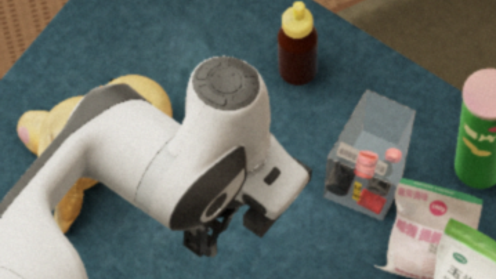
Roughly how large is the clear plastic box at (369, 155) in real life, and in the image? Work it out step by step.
Real size ≈ 15.2 cm
Opposite edges: (349, 207), (391, 101)
Apparent size = √((391 - 349)² + (207 - 101)²) = 114 px
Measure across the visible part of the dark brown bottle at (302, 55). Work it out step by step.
Real size ≈ 5.3 cm
Opposite edges: (278, 55), (317, 55)
Apparent size = 317 - 278 = 39 px
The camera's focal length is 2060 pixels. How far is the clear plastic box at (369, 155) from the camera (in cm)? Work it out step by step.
Distance from the camera = focal length · real size / apparent size = 2060 · 15.2 / 114 = 274.7 cm
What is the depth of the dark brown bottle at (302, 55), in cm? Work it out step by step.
Distance from the camera = focal length · real size / apparent size = 2060 · 5.3 / 39 = 279.9 cm
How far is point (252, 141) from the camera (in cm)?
212.4
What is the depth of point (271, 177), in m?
2.195
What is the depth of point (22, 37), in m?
3.421
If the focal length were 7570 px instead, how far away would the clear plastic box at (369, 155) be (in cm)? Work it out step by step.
Distance from the camera = focal length · real size / apparent size = 7570 · 15.2 / 114 = 1009.3 cm
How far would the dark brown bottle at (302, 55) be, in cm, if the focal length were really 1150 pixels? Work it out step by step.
Distance from the camera = focal length · real size / apparent size = 1150 · 5.3 / 39 = 156.3 cm
